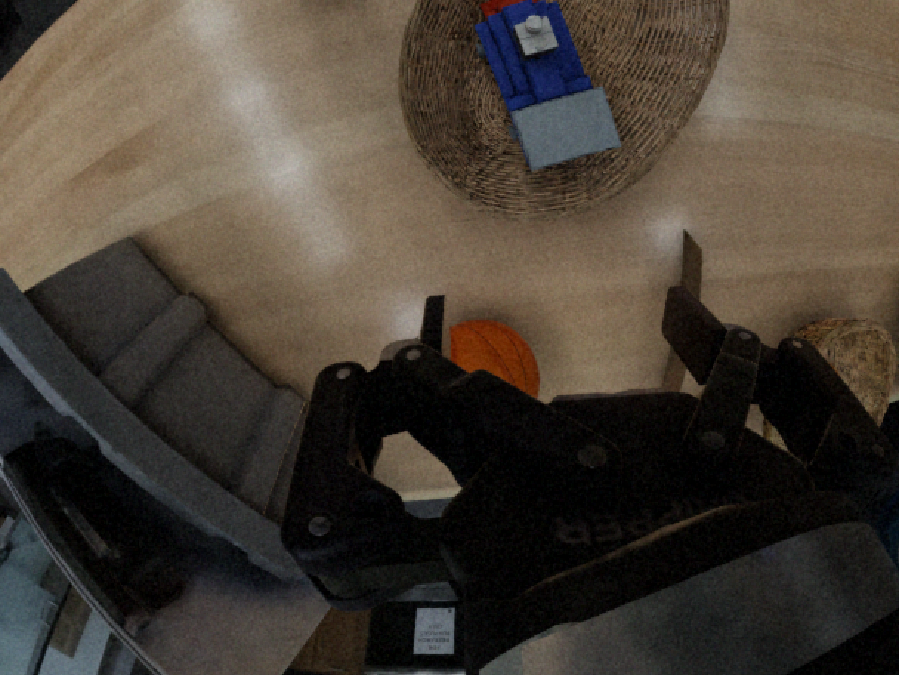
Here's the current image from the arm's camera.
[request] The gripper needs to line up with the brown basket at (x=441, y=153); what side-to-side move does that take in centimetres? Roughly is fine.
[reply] 5 cm to the left
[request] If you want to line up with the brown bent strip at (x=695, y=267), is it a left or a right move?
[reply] right
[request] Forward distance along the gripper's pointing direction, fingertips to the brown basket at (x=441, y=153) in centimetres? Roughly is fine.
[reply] 9 cm
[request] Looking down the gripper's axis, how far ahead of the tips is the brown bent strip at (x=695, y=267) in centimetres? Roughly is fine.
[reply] 10 cm
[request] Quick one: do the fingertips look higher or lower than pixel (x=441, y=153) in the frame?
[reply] lower
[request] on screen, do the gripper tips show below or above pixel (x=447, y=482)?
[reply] above
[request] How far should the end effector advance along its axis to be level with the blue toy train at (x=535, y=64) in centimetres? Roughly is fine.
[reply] 7 cm
